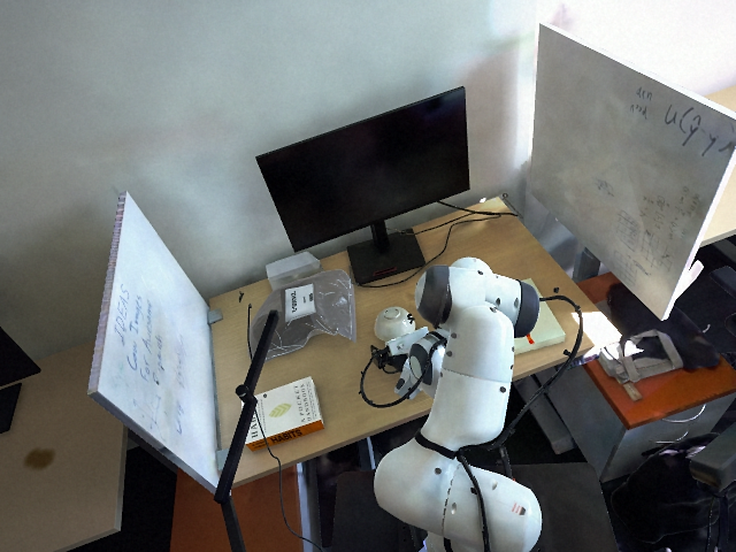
In camera coordinates, the black monitor at 409,165 has a depth of 1.44 m.
In camera coordinates, the spot at 627,523 has a depth of 1.69 m.
In camera coordinates, the spot at 301,544 has a depth of 1.41 m.
In camera coordinates, the spot at 361,367 has a depth of 1.45 m.
In camera coordinates, the spot at 476,114 has a depth of 1.64 m.
In camera coordinates, the spot at 557,472 has a depth of 1.09 m.
The spot at 557,472 lies at a distance from the black monitor at 409,165 of about 0.91 m.
